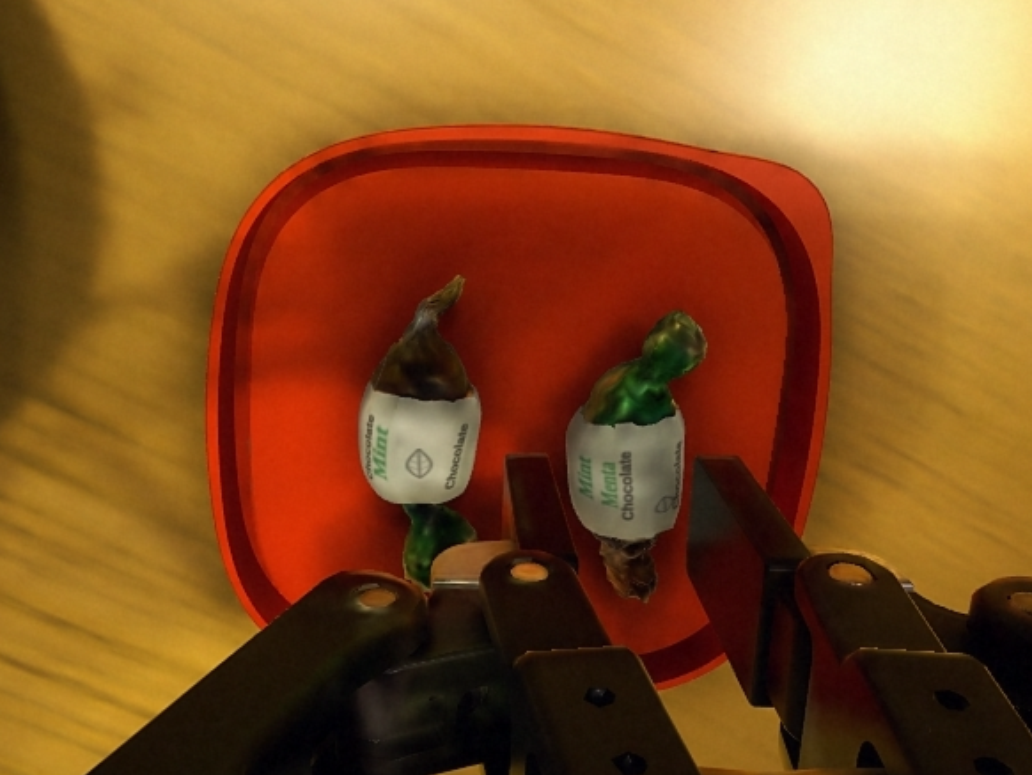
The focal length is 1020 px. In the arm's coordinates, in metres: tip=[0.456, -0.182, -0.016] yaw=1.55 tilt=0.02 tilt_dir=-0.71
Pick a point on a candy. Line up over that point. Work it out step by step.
Candy: at (630, 447)
Where the gripper would land: (607, 483)
Gap right in the image ≈ 0.004 m
Gap up in the image ≈ 0.007 m
Image right, in the arm's axes = (cos(yaw), sin(yaw)) = (cos(1.55), sin(1.55)) = (0.021, 1.000)
Image up, in the arm's axes = (-sin(yaw), cos(yaw)) = (-1.000, 0.021)
Move = gap right × image right + gap up × image up = 0.004 × (0.021, 1.000) + 0.007 × (-1.000, 0.021) = (-0.007, 0.004) m
New position = tip + move = (0.456, -0.182) + (-0.007, 0.004) = (0.449, -0.178) m
Distance to move = √((-0.007)² + 0.004²) = 0.008 m
Lined up before the move (within 0.02 m)? 0.008 < 0.02, so yes
